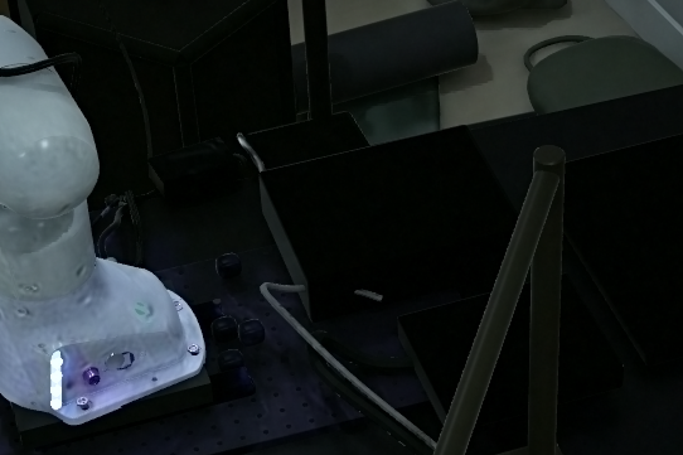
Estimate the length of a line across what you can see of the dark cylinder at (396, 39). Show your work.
Actual size ≈ 12.3 cm
Endpoints: (390, 17), (408, 82)
Size in the image = √((408 − 390)² + (82 − 17)²) = 67 px
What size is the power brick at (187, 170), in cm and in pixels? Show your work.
Actual size ≈ 10.2 cm
Endpoints: (152, 181), (234, 156)
Size in the image = √((234 − 152)² + (181 − 156)²) = 86 px
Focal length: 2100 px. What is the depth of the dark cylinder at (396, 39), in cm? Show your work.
Depth = focal length × actual size / size in the image = 2100 × 12.3 / 67 = 385.5 cm
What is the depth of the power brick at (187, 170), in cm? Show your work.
Depth = focal length × actual size / size in the image = 2100 × 10.2 / 86 = 249.1 cm
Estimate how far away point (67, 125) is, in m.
1.901
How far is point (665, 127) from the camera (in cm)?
258.1
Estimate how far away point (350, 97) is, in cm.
378.8
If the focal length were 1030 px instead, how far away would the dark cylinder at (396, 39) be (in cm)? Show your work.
Depth = focal length × actual size / size in the image = 1030 × 12.3 / 67 = 189.1 cm
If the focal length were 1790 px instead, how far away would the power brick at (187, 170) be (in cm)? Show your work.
Depth = focal length × actual size / size in the image = 1790 × 10.2 / 86 = 212.3 cm
